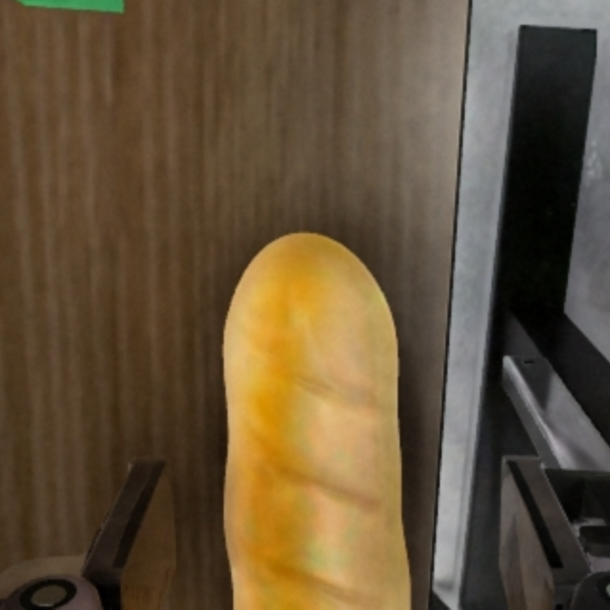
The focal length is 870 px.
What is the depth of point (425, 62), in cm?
14.6
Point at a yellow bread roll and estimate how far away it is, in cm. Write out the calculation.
Location: (293, 435)
Opposite edges: (229, 428), (397, 419)
Size in the image = √((397 − 229)² + (428 − 419)²) = 168 px
Physical size ≈ 2.8 cm
Distance = focal length × physical size ÷ size in the image = 870 × 2.8 ÷ 168 = 14.5 cm
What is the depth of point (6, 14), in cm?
14.4
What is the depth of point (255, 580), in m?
0.144
